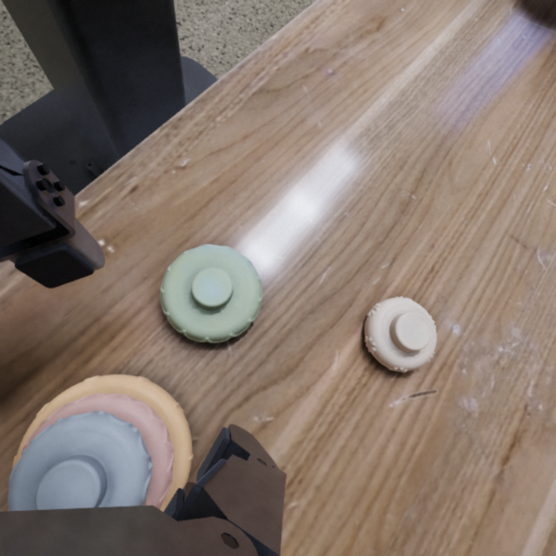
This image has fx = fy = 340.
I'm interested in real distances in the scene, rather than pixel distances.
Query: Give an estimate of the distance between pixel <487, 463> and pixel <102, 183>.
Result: About 0.336 meters
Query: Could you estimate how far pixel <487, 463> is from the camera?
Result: About 0.240 meters
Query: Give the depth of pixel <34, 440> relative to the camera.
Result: About 0.159 meters
